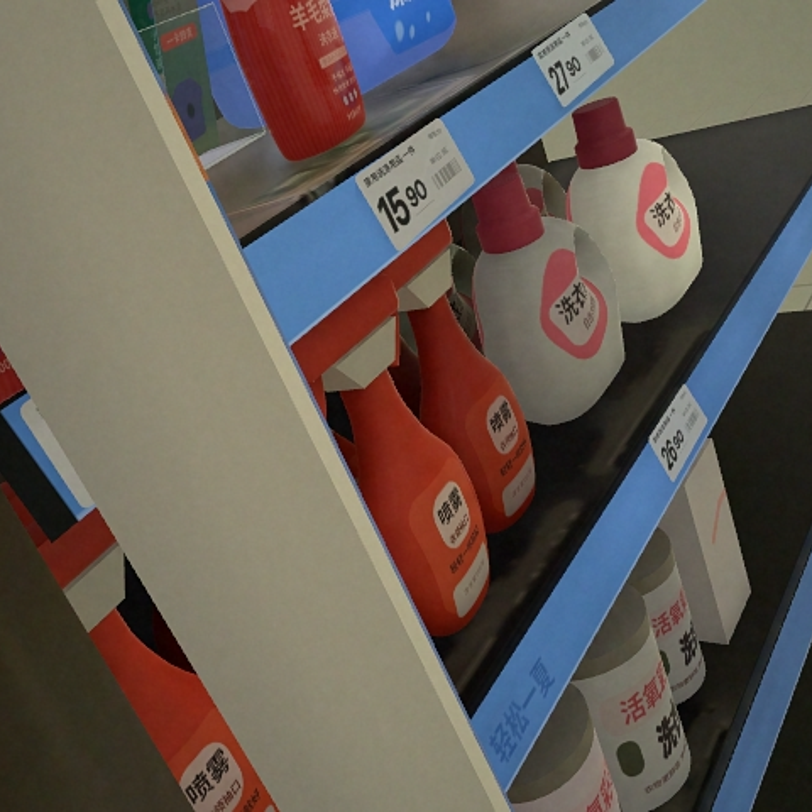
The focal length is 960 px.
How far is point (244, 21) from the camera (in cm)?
46.6
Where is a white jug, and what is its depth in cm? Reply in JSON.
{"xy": [528, 310], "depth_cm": 65.8}
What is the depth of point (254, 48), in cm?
46.9
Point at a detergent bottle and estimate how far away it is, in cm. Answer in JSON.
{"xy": [300, 105], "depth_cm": 47.9}
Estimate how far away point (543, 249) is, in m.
0.660
